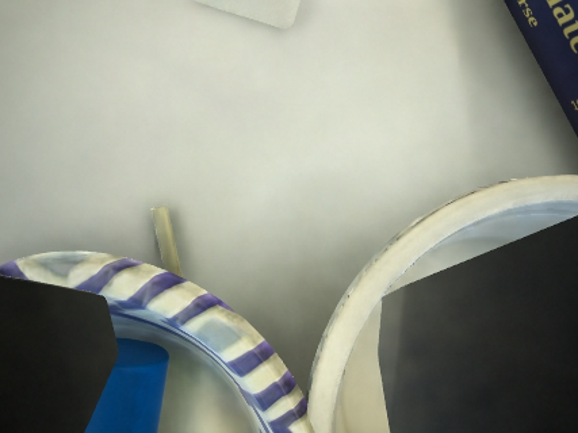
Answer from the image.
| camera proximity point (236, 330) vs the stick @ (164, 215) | point (236, 330) |
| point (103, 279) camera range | 5.9 inches |
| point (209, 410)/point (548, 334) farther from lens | point (209, 410) |
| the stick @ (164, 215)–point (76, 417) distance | 5.0 inches |
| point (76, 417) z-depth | 2.7 inches |
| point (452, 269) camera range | 1.6 inches |
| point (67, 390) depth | 2.6 inches |
